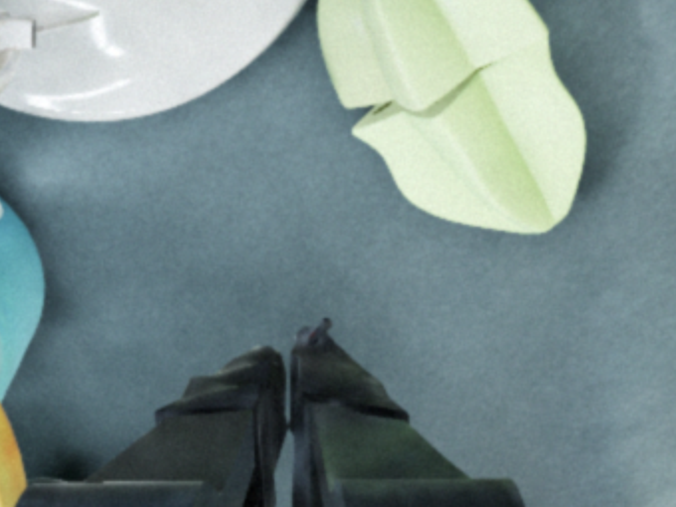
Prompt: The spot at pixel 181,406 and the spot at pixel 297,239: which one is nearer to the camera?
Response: Should be the spot at pixel 181,406.

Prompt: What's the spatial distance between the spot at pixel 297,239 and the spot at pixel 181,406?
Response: Just about 15.6 centimetres.

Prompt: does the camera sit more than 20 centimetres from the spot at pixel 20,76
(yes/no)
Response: Yes.

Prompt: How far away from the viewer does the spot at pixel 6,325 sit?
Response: That's 30.3 centimetres.

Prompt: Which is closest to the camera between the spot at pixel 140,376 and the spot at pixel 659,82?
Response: The spot at pixel 659,82.

